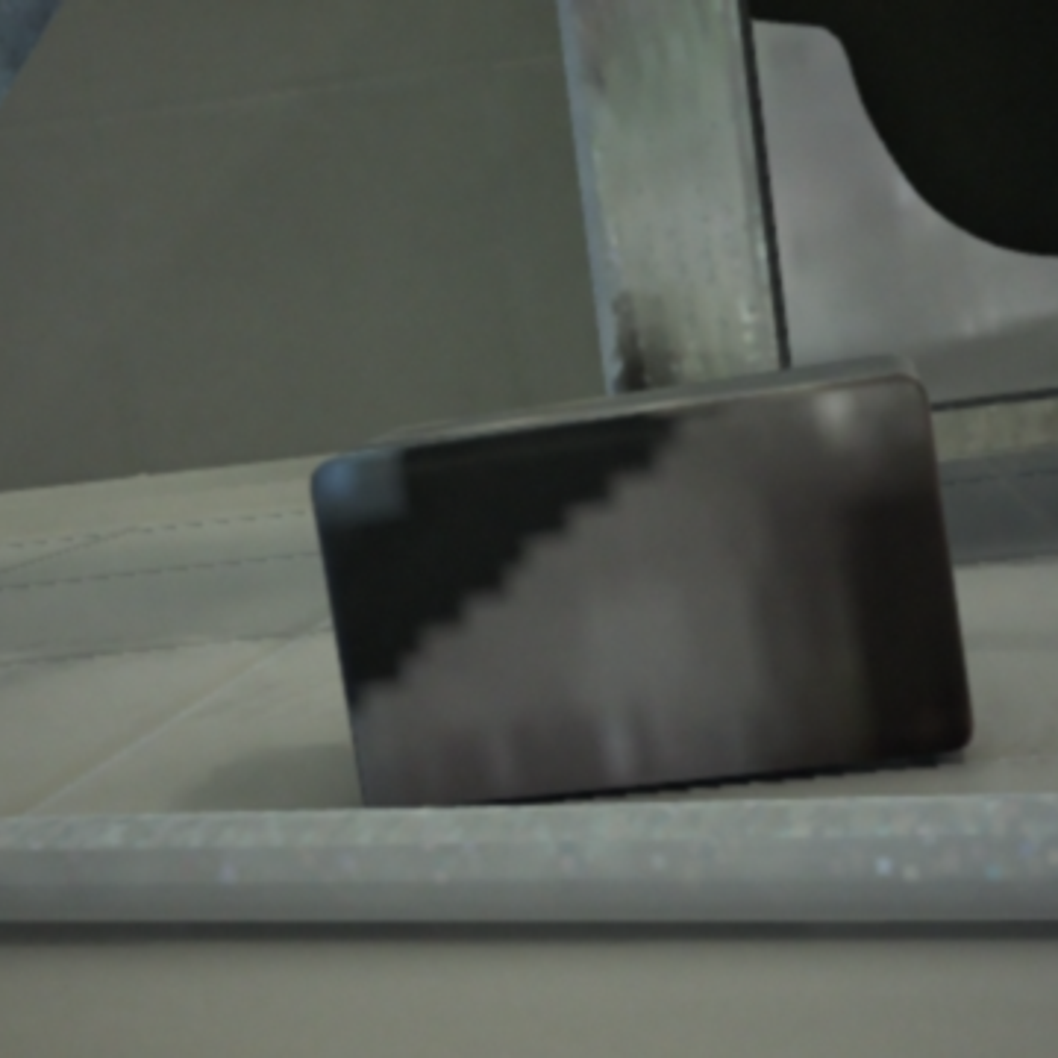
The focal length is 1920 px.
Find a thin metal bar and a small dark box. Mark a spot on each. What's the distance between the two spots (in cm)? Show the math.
Thin metal bar: pixel (151, 877), depth ≈ 13.0 cm
Small dark box: pixel (553, 524), depth ≈ 15.4 cm
Gap in the image plane ≈ 3.6 cm
Depth gap = 15.4 - 13.0 = 2.4 cm
Straight-line distance = sqrt(gap in the image plane^2 + depth gap^2) = sqrt(3.6^2 + 2.4^2) = 4.3 cm
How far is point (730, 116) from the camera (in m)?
0.249
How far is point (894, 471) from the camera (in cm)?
15.2
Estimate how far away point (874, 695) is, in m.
0.154
